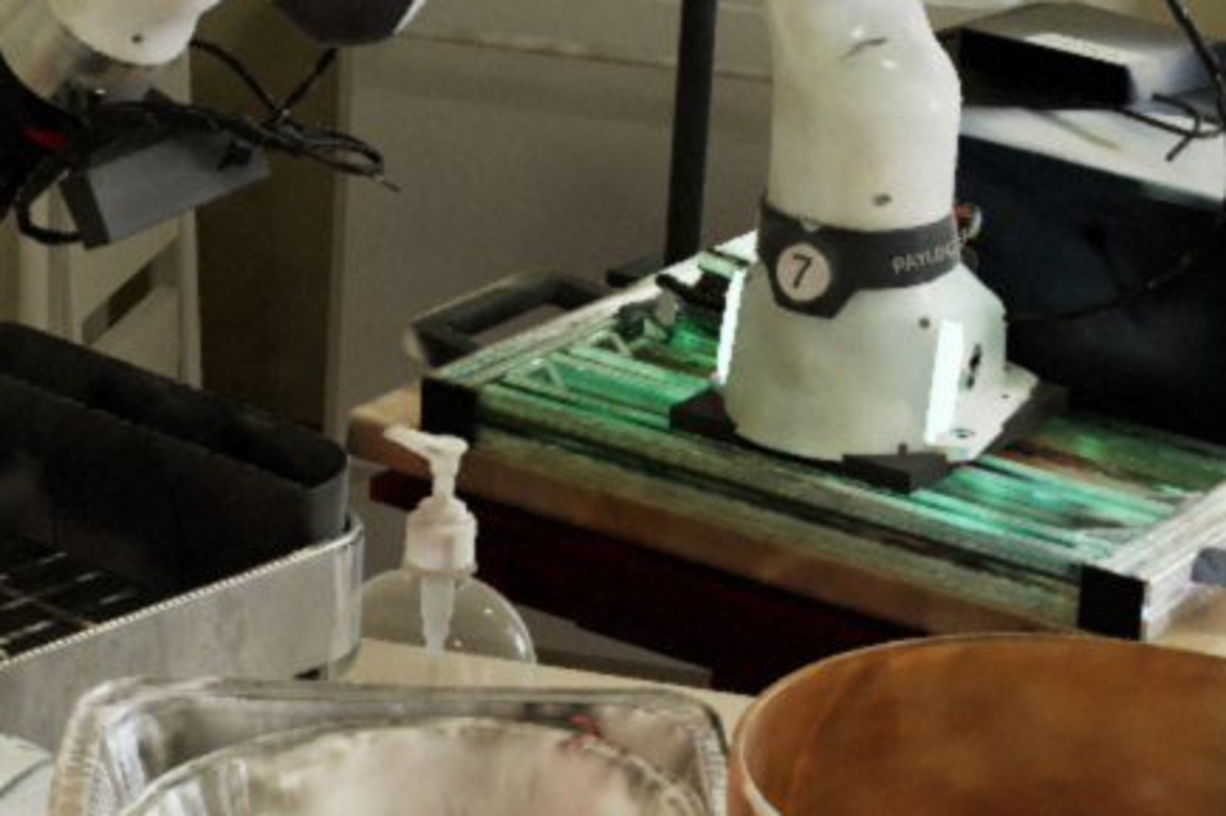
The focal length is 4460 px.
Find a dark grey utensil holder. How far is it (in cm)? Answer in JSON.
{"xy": [52, 419], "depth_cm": 234.8}
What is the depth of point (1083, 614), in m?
2.549
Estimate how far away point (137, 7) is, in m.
2.231
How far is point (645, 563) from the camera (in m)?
2.713
